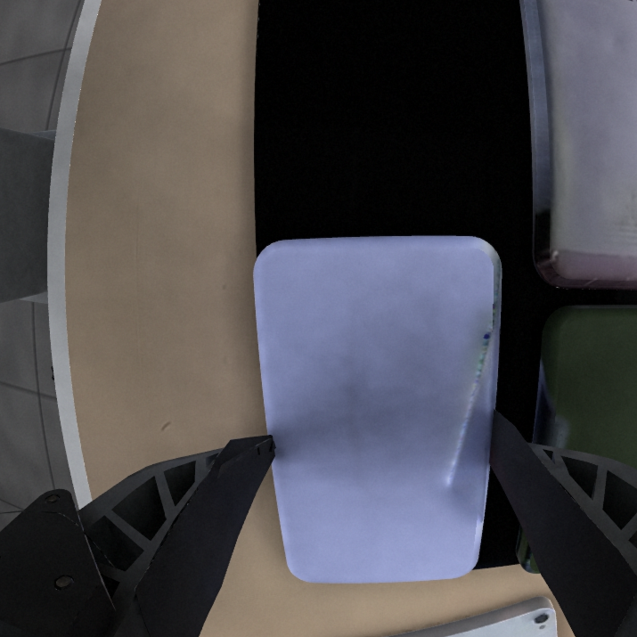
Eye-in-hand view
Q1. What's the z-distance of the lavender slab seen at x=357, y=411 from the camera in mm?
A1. It's roughly 116 mm from the lens.

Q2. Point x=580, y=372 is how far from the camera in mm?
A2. Point x=580, y=372 sits about 105 mm away.

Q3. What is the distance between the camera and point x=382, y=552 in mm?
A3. About 124 mm.

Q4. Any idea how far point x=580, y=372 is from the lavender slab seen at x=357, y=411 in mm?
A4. Approximately 65 mm.

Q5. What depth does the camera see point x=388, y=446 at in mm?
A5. 117 mm.

